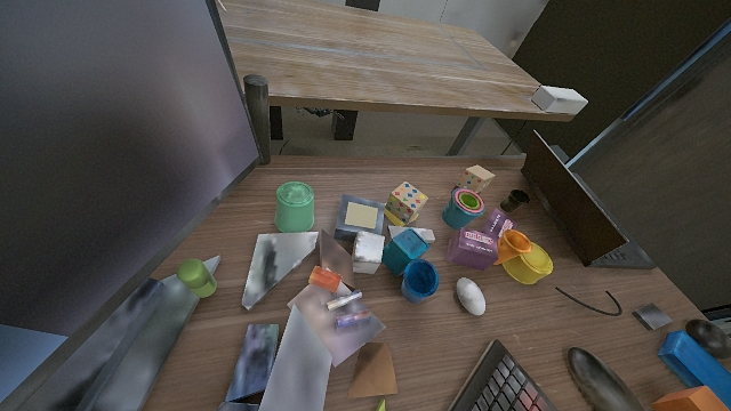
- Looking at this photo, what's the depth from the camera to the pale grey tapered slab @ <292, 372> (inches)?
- It's about 11.1 inches away.
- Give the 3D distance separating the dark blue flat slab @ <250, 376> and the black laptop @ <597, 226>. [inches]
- About 26.7 inches, straight-line.
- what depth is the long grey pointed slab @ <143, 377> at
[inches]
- 12.4 inches, roughly.
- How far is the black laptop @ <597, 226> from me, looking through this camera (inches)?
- The camera is 20.0 inches from the black laptop @ <597, 226>.
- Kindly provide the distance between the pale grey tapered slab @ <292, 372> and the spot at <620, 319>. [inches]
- ~26.7 inches
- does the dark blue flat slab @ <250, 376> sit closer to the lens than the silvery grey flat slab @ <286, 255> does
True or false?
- true
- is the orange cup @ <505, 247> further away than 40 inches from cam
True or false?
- false
